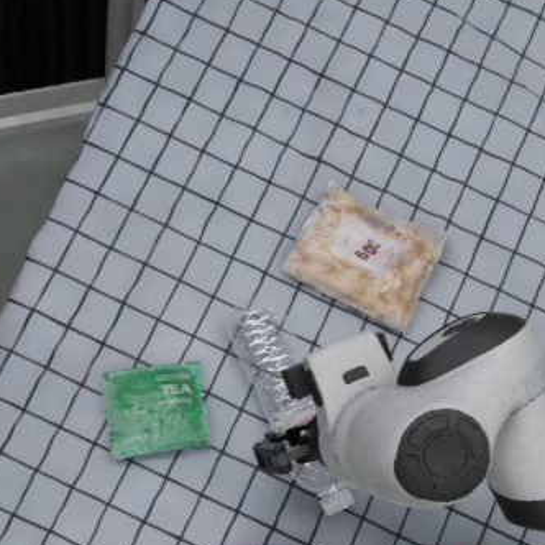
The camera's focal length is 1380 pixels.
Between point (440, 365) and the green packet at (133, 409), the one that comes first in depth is point (440, 365).
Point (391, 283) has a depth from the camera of 1.41 meters.
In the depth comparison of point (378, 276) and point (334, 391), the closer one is point (334, 391).
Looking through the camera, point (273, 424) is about 1.34 meters away.
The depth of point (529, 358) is 1.04 meters.
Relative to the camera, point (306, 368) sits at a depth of 1.14 meters.
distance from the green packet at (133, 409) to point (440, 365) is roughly 0.41 meters
